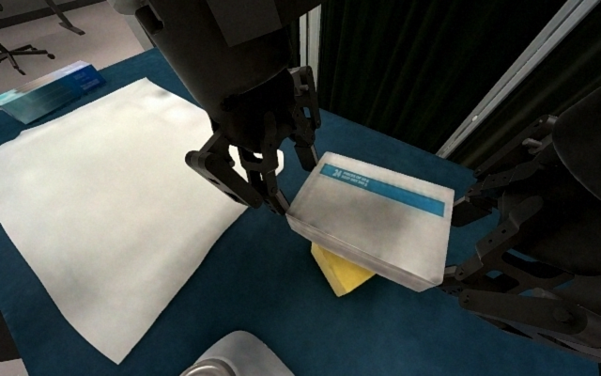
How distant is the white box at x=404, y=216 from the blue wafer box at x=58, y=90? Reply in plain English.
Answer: Close to 82.2 cm.
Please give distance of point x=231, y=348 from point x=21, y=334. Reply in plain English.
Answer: Best guess: 29.6 cm.
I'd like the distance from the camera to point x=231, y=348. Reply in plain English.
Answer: Roughly 17.6 cm.
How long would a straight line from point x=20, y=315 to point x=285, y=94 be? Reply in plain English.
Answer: Roughly 44.3 cm.
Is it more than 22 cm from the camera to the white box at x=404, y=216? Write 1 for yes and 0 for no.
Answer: 0
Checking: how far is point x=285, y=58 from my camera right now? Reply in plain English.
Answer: About 11.1 cm.
